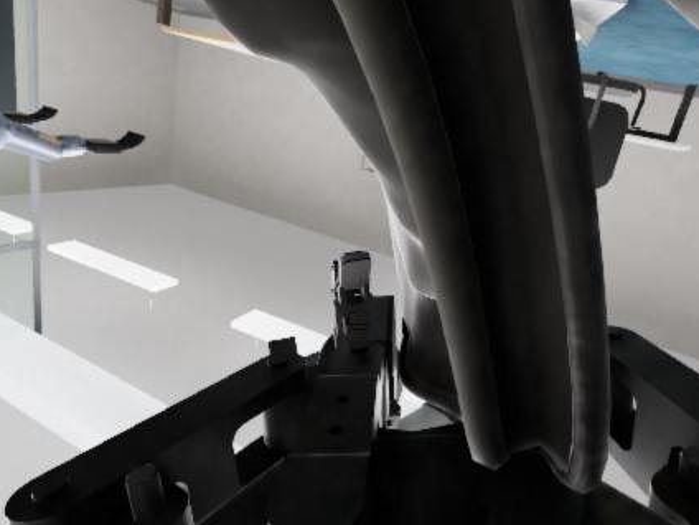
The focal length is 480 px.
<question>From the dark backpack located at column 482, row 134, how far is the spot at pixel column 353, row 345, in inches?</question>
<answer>3.5</answer>
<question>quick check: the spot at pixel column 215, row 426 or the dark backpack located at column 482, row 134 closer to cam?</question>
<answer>dark backpack located at column 482, row 134</answer>
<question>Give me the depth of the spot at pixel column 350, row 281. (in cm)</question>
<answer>36.0</answer>
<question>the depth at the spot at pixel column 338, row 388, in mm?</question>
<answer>90</answer>
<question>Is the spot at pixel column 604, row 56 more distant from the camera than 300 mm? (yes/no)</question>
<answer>Yes.</answer>
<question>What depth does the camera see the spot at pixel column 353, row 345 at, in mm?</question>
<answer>115</answer>
